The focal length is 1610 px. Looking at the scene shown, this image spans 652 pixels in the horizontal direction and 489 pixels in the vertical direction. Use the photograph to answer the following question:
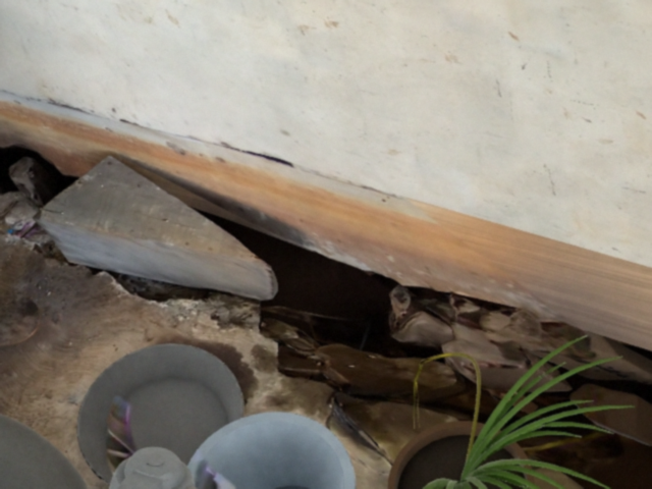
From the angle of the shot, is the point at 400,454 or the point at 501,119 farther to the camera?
the point at 400,454

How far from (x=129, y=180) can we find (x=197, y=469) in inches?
19.54

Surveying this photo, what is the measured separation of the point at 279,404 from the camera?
231.0cm

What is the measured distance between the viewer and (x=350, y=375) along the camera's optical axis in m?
2.324

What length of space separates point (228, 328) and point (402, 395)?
0.293m

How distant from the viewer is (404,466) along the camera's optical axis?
6.838 feet

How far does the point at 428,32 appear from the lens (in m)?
1.827

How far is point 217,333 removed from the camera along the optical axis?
239.5 cm

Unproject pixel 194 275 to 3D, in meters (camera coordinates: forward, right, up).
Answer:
(2.418, -0.199, -0.047)

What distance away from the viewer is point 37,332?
2.441m

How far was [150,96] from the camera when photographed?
2200 millimetres

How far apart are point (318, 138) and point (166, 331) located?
46.7 centimetres

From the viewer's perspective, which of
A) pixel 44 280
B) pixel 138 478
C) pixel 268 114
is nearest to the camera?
pixel 138 478

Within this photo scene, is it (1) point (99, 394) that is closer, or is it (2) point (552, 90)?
(2) point (552, 90)

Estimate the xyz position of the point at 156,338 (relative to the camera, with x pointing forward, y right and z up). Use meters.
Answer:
(2.405, -0.254, -0.141)

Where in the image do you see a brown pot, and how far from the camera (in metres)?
(443, 443), 2.095 metres

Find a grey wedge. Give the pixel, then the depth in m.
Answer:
[157, 227], 2.330 m

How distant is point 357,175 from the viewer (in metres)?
2.143

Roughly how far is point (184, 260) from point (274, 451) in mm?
364
